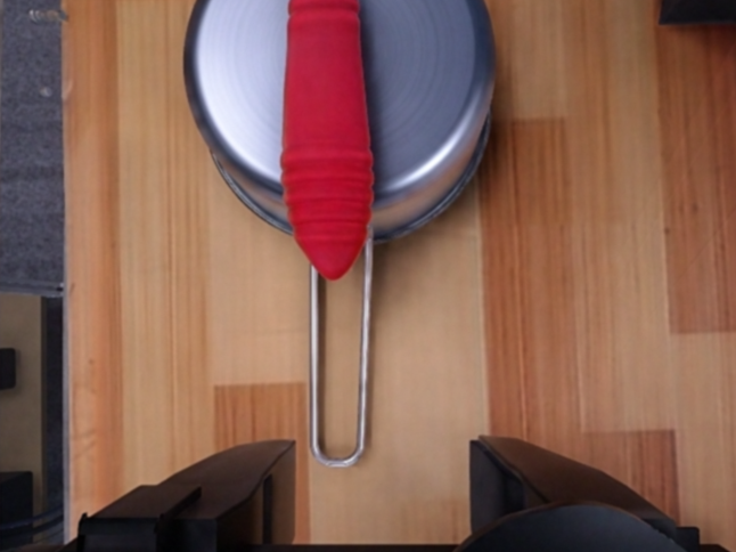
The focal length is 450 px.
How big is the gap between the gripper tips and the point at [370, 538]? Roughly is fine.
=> 2 inches
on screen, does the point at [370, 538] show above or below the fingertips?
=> below
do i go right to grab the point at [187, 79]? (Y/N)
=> N
